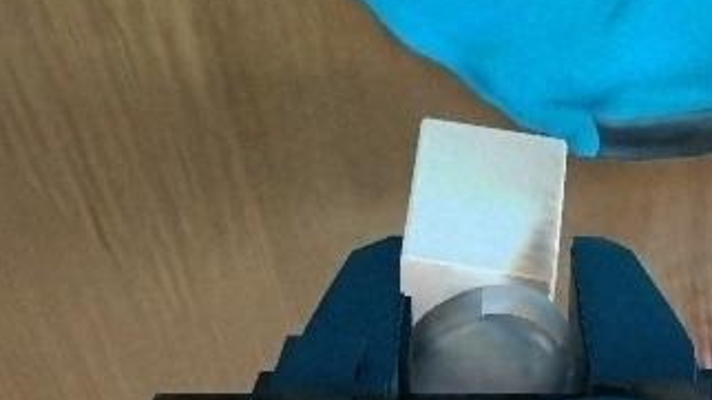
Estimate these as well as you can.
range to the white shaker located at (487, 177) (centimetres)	18.3
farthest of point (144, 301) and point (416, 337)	point (144, 301)
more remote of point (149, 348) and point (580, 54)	point (149, 348)
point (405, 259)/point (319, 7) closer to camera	point (405, 259)
